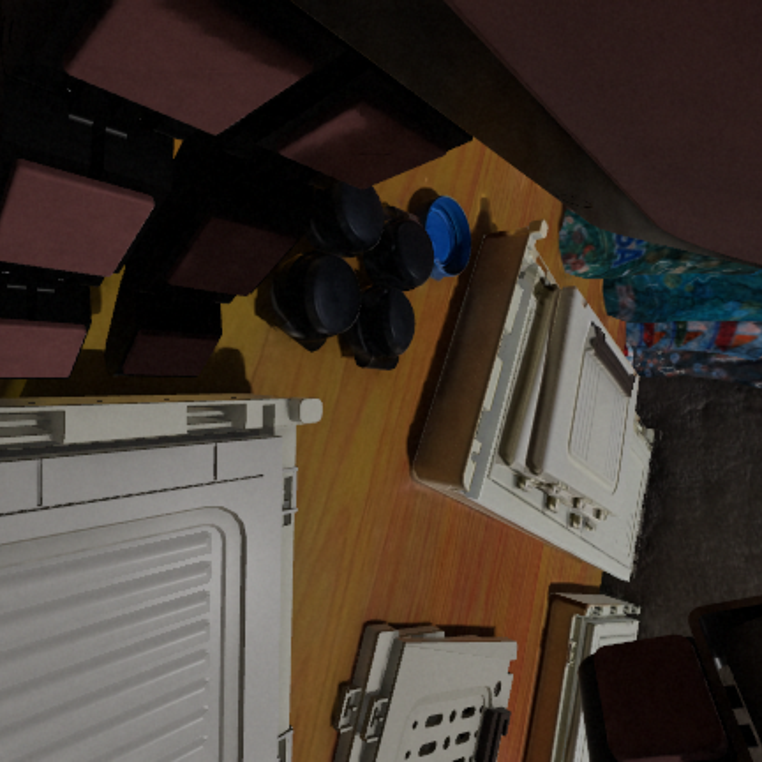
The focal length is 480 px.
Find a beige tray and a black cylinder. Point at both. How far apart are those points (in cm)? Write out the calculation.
Beige tray: pixel (475, 339), depth ~ 36.9 cm
Black cylinder: pixel (383, 321), depth ~ 27.8 cm
Gap across the image ~ 6.3 cm
Depth gap = 36.9 - 27.8 = 9.1 cm
Total distance = sqrt(gap across the image**2 + depth gap**2) = sqrt(6.3**2 + 9.1**2) = 11.1 cm
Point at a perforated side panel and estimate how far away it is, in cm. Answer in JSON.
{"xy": [373, 658], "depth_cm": 30.7}
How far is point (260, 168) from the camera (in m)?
0.114
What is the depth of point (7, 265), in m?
0.115
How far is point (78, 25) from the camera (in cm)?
6.3
